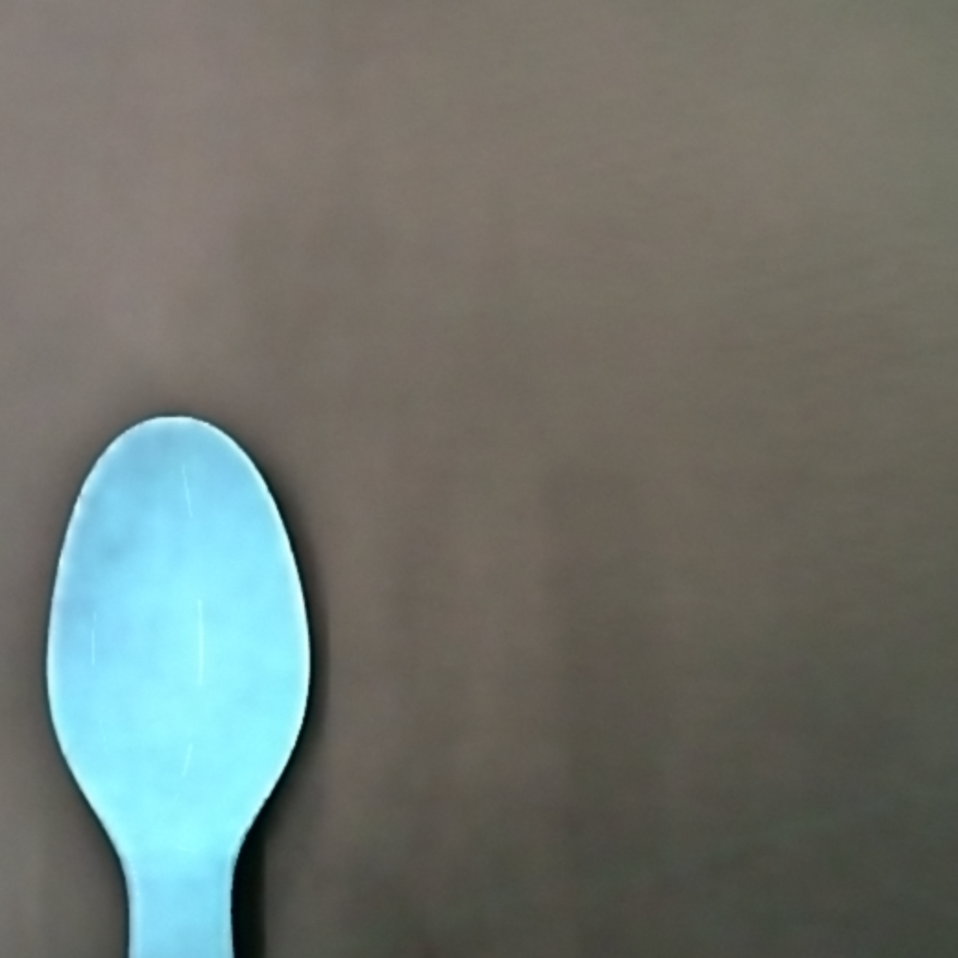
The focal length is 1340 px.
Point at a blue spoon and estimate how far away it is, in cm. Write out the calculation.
Pixel: (152, 687)
Edge pixels: (61, 751), (291, 751)
Span in the image = 291 − 61 = 230 px
True span ≈ 2.9 cm
Depth = focal length × true span ÷ span in the image = 1340 × 2.9 ÷ 230 = 16.9 cm
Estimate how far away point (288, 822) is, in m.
0.174
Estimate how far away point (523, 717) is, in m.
0.178
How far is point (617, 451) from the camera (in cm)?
18.8
